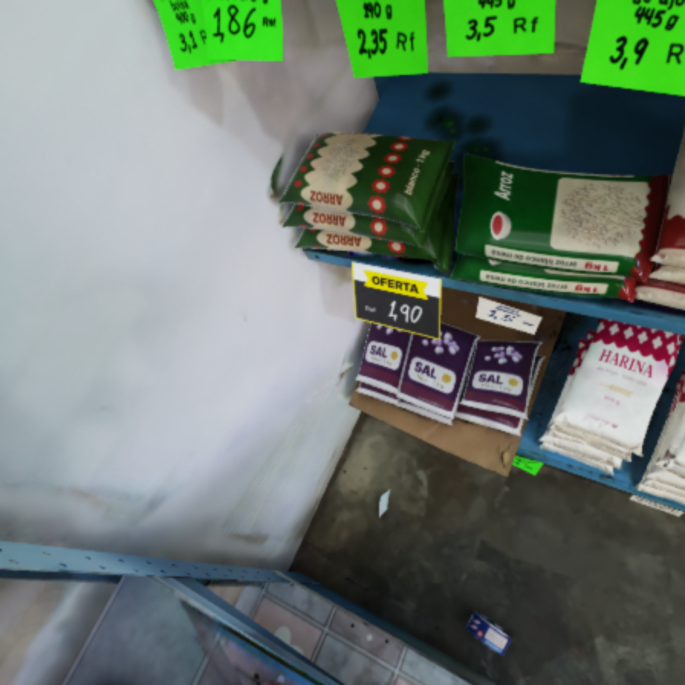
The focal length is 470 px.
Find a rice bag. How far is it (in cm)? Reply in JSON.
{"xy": [584, 228], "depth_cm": 55.0}
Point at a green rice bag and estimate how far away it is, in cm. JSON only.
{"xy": [367, 172], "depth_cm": 62.7}
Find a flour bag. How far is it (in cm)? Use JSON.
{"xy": [626, 396], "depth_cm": 76.3}
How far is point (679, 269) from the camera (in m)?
0.520
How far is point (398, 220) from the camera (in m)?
0.627
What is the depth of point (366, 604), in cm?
105.0
